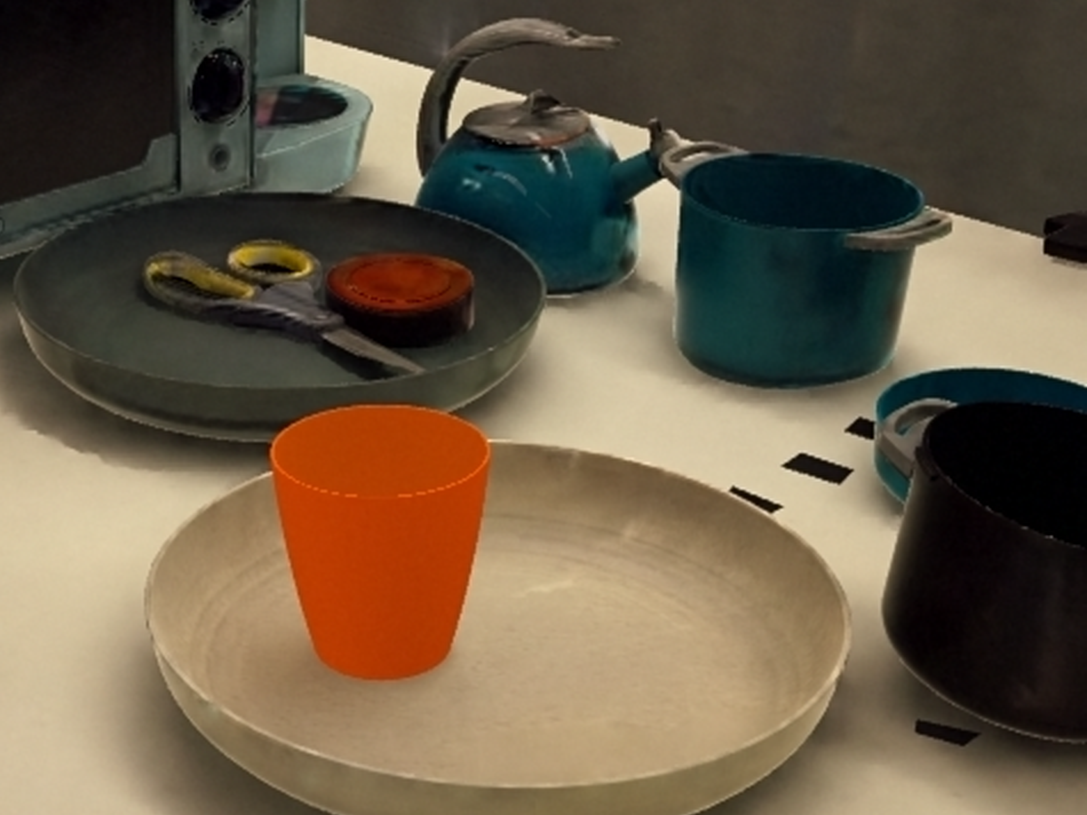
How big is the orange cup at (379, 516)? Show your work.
True size ≈ 10.1 cm
Edge pixels: (379, 405), (379, 679)
Size in the image = 679 − 405 = 274 px
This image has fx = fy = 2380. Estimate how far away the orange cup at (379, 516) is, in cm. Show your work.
Depth = focal length × true size ÷ size in the image = 2380 × 10.1 ÷ 274 = 87.7 cm
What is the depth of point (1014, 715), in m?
0.811
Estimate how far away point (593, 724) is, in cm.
82.7
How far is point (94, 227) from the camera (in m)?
1.192
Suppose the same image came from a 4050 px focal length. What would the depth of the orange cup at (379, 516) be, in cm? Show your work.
Depth = focal length × true size ÷ size in the image = 4050 × 10.1 ÷ 274 = 149.3 cm
